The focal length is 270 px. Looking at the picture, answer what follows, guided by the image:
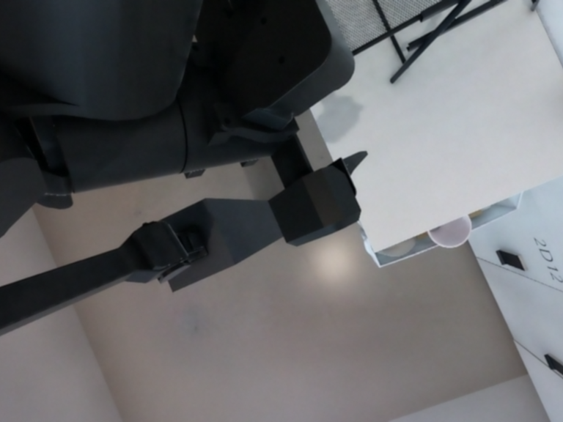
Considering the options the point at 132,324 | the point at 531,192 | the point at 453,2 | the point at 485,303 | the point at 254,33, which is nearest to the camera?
the point at 254,33

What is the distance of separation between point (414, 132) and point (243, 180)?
958mm

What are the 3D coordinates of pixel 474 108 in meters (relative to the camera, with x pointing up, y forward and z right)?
(0.174, 0.427, 0.327)

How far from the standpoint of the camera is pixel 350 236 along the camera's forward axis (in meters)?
1.216

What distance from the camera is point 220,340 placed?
1.370 m

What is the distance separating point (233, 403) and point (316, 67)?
1.618 m

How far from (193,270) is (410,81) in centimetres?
52.6

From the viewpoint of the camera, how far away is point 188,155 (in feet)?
0.468

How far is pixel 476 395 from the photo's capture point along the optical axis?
111.4 cm

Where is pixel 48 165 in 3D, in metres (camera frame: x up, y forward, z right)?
(0.018, 0.117, -0.090)

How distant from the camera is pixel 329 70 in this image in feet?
0.391

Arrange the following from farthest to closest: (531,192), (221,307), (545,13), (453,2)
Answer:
(221,307) > (531,192) > (545,13) > (453,2)

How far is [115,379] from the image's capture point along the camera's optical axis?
4.929ft

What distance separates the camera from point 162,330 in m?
1.436

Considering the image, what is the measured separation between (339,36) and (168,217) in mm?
505

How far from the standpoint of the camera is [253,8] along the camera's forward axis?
127mm

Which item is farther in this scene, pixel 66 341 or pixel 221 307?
pixel 66 341

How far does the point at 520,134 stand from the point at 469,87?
11.4 cm

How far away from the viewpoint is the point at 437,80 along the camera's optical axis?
1.440 feet

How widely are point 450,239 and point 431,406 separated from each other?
3.333ft

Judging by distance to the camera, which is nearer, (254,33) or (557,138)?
(254,33)

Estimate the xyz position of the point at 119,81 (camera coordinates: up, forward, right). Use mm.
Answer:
(37, 84, -46)

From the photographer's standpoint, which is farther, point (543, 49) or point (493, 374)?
point (493, 374)
